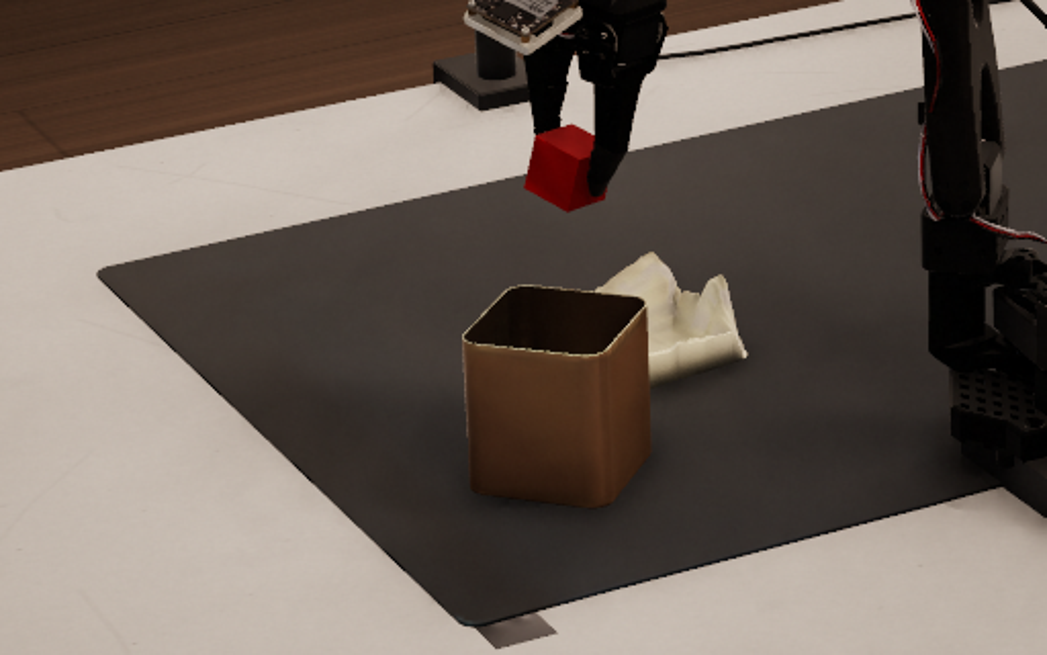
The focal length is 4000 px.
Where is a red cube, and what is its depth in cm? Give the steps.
Location: (555, 168)
Endpoints: (552, 130), (570, 210)
Size in pixels = √((570 - 552)² + (210 - 130)²) = 82 px
True size ≈ 4.2 cm
Distance from the camera = focal length × true size / size in pixels = 4000 × 4.2 / 82 = 204.9 cm
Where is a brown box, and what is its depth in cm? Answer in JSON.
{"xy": [581, 449], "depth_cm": 191.6}
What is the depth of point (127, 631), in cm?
183.9
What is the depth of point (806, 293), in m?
2.156
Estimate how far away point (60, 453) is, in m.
2.016
